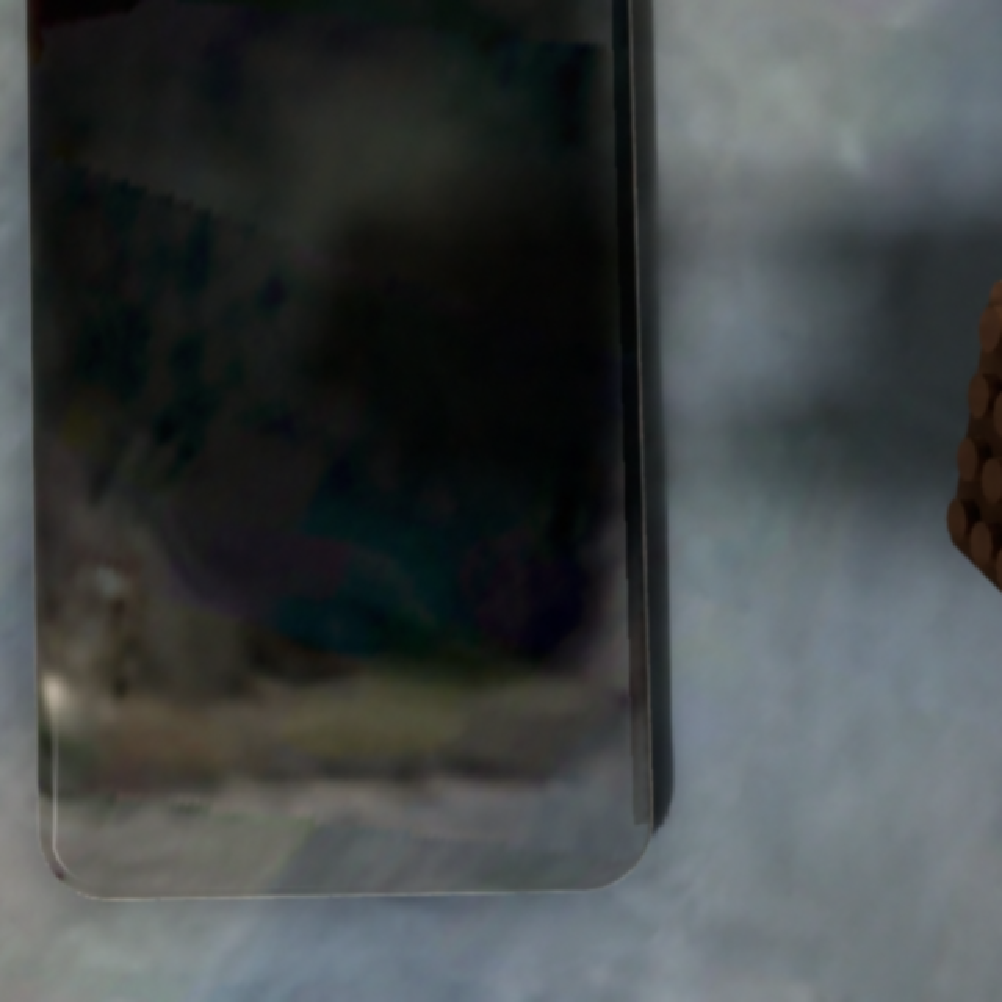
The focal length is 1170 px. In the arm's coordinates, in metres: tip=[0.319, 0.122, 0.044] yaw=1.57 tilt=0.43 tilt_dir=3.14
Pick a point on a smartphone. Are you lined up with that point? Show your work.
Smartphone: at (392, 459)
Where the gripper would land: (421, 425)
Offset right in the image: about -0.003 m
Offset up in the image: about -0.004 m
Image right, in the arm's axes = (cos(yaw), sin(yaw)) = (cos(1.57), sin(1.57)) = (0.001, 1.000)
Image up, in the arm's axes = (-sin(yaw), cos(yaw)) = (-1.000, 0.001)
Move = offset right * image right + offset up * image up = -0.003 * (0.001, 1.000) + (-0.004) * (-1.000, 0.001) = (0.004, -0.003) m
Target = tip + move = (0.319, 0.122) + (0.004, -0.003) = (0.323, 0.119) m
Distance to move = sqrt(0.004^2 + (-0.003)^2) = 0.005 m
Lined up (within 0.02 m)? 0.005 < 0.02, so yes
